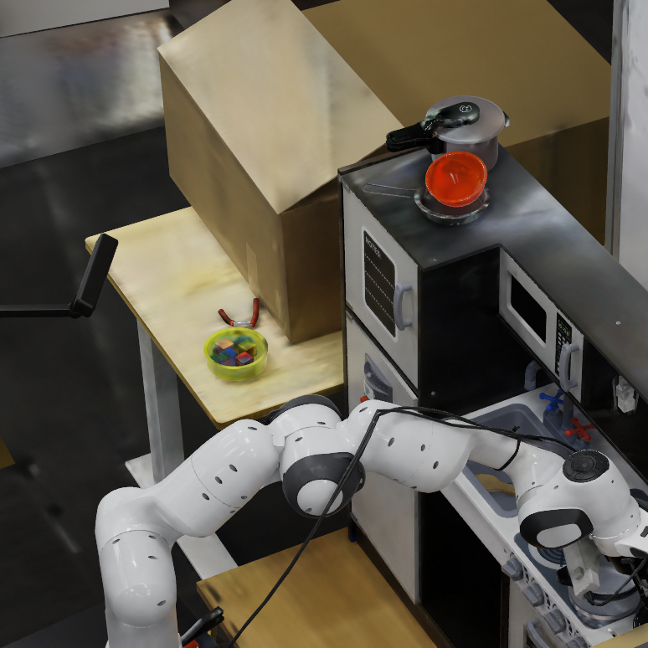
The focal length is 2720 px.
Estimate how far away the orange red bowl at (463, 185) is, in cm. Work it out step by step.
Physical size ≈ 10.6 cm
Opposite edges: (425, 179), (486, 179)
Size in the image = 486 - 425 = 61 px
Distance = focal length · physical size / size in the image = 2720 · 10.6 / 61 = 472.7 cm
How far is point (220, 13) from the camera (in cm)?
543.6
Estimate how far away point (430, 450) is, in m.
4.071
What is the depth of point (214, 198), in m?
5.396
